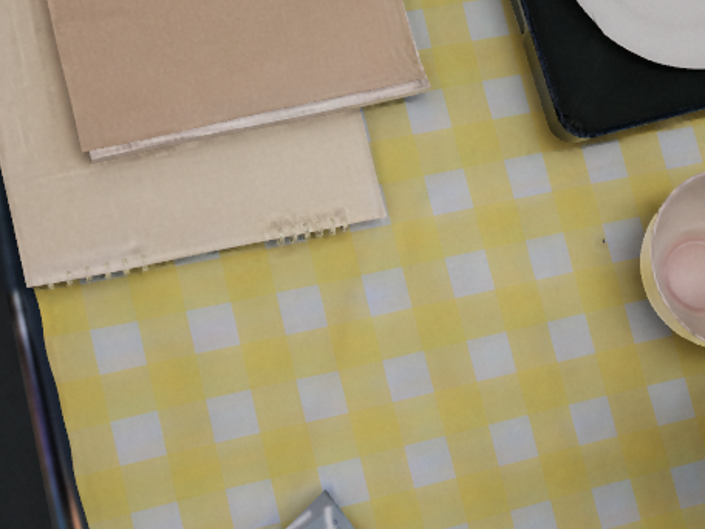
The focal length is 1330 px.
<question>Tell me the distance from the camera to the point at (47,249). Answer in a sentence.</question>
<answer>The z-distance from the camera to the point at (47,249) is 78.0 cm.</answer>
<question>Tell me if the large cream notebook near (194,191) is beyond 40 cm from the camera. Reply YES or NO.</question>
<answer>YES</answer>
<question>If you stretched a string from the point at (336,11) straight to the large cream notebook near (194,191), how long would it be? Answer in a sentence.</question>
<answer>A string stretched from the point at (336,11) to the large cream notebook near (194,191) would measure 14.6 cm.</answer>
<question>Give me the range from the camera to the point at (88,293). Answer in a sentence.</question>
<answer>Looking through the camera, the point at (88,293) is about 79.1 cm away.</answer>
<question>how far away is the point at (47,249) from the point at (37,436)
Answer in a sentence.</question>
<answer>The actual distance between the point at (37,436) and the point at (47,249) is close to 10.8 cm.</answer>
